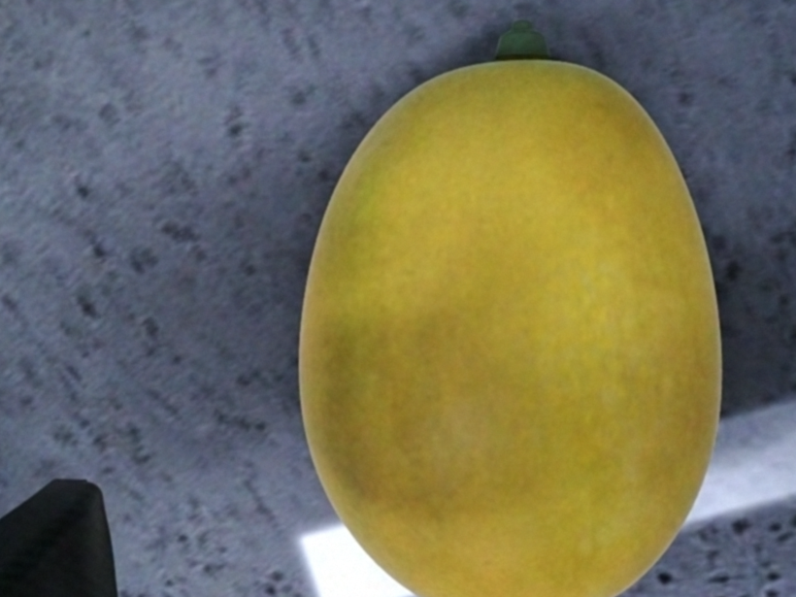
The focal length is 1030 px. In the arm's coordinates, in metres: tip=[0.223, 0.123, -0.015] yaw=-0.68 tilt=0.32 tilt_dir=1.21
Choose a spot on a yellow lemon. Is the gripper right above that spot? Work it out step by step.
Yellow lemon: at (507, 238)
Where the gripper would land: (498, 515)
Offset right in the picture ≈ 0.001 m
Offset up in the picture ≈ 0.035 m
Picture right, in the arm's axes = (cos(yaw), sin(yaw)) = (cos(-0.68), sin(-0.68)) = (0.778, -0.629)
Picture up, in the arm's axes = (-sin(yaw), cos(yaw)) = (0.629, 0.778)
Move = offset right · picture right + offset up · picture up = 0.001 · (0.778, -0.629) + 0.035 · (0.629, 0.778) = (0.023, 0.027) m
New position = tip + move = (0.223, 0.123) + (0.023, 0.027) = (0.246, 0.150) m
Distance to move = √(0.023² + 0.027²) = 0.035 m
Lined up (within 0.02 m)? 0.035 ≥ 0.02, so no
